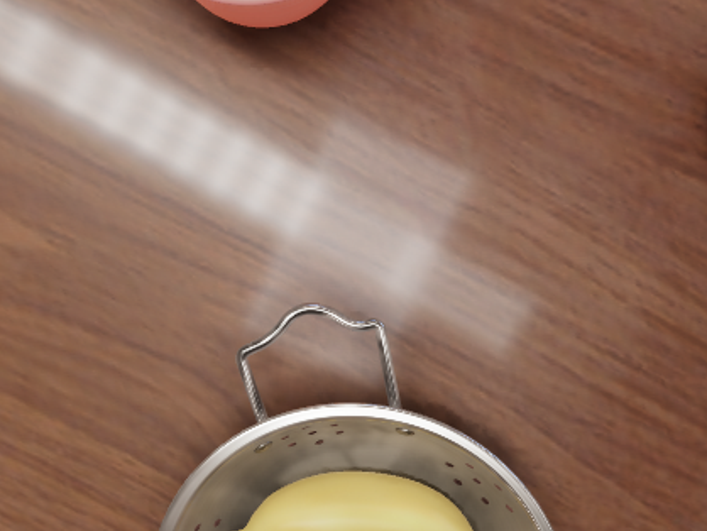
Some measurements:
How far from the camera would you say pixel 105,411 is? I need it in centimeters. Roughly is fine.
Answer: approx. 19 cm
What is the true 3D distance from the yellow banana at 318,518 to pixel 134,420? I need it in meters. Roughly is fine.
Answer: approx. 0.06 m
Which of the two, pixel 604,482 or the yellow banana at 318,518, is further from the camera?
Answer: pixel 604,482
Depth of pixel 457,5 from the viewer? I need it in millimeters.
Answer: approx. 187 mm
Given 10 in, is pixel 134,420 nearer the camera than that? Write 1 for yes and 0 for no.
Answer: 1
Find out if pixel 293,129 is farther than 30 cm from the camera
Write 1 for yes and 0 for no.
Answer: 0
